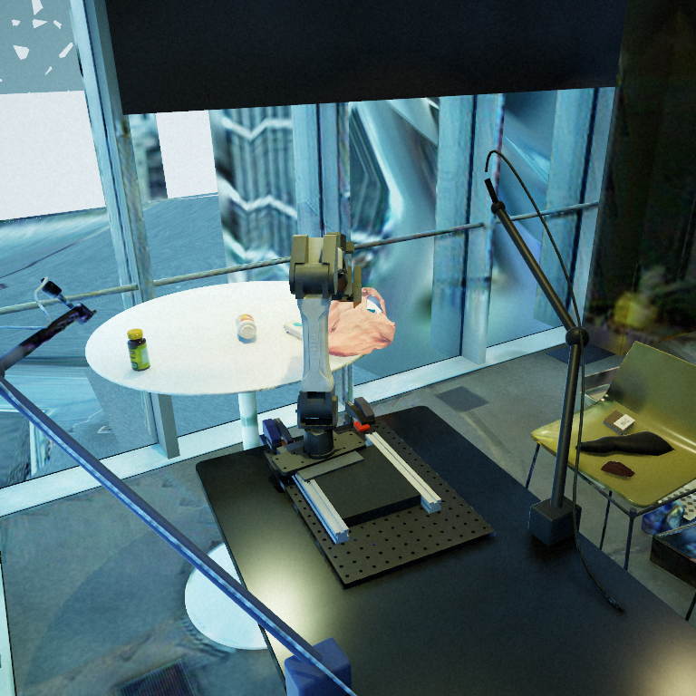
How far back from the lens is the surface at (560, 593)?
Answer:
Approximately 105 cm.
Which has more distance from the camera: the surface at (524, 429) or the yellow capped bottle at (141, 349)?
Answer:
It's the surface at (524, 429).
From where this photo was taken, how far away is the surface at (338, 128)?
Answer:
Approximately 301 cm.
